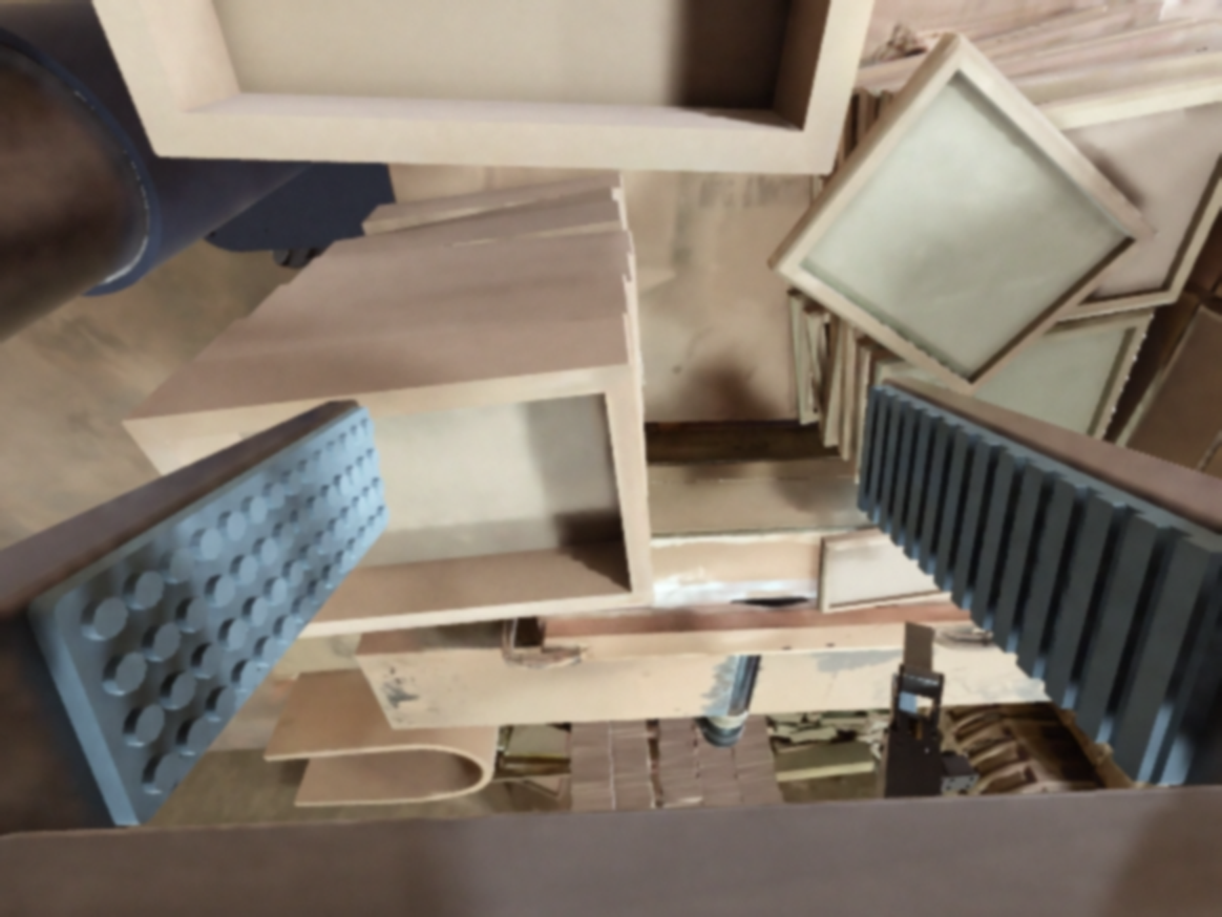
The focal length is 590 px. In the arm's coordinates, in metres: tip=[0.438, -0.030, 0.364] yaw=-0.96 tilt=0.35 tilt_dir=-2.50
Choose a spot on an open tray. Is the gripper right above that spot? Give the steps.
Open tray: pixel (321, 321)
Going straight down, the gripper lands at: (595, 113)
Error right in the image ≈ -0.123 m
Error up in the image ≈ -0.041 m
Image right, in the arm's axes = (cos(yaw), sin(yaw)) = (cos(-0.96), sin(-0.96)) = (0.574, -0.819)
Image up, in the arm's axes = (-sin(yaw), cos(yaw)) = (0.819, 0.574)
Move = error right * image right + error up * image up = -0.123 * (0.574, -0.819) + (-0.041) * (0.819, 0.574) = (-0.104, 0.077) m
Goal = tip + move = (0.438, -0.030) + (-0.104, 0.077) = (0.334, 0.047) m
Length of the move = sqrt((-0.104)^2 + 0.077^2) = 0.129 m
Lined up (within 0.02 m)? 0.129 >= 0.02, so no
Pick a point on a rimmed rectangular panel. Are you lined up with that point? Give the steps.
Rimmed rectangular panel: pixel (955, 218)
Going straight down, the gripper lands at: (595, 113)
Error right in the image ≈ 0.198 m
Error up in the image ≈ -0.043 m
Image right, in the arm's axes = (cos(yaw), sin(yaw)) = (cos(-0.96), sin(-0.96)) = (0.574, -0.819)
Image up, in the arm's axes = (-sin(yaw), cos(yaw)) = (0.819, 0.574)
Move = error right * image right + error up * image up = 0.198 * (0.574, -0.819) + (-0.043) * (0.819, 0.574) = (0.078, -0.187) m
Goal = tip + move = (0.438, -0.030) + (0.078, -0.187) = (0.516, -0.217) m
Length of the move = sqrt(0.078^2 + (-0.187)^2) = 0.203 m
Lined up (within 0.02 m)? 0.203 >= 0.02, so no
